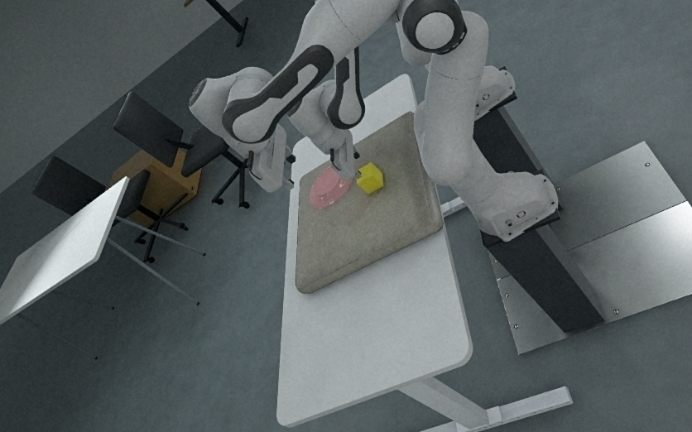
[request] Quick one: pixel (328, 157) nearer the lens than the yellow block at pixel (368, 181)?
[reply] No.
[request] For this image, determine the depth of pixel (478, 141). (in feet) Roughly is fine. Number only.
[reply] 6
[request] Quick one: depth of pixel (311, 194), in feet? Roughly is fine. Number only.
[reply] 6
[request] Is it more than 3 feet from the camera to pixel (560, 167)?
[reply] Yes.
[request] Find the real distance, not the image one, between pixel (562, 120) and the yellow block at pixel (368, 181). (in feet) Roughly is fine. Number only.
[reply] 4
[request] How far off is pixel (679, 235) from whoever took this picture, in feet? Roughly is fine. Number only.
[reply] 5
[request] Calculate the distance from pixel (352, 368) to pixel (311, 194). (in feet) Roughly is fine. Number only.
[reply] 2
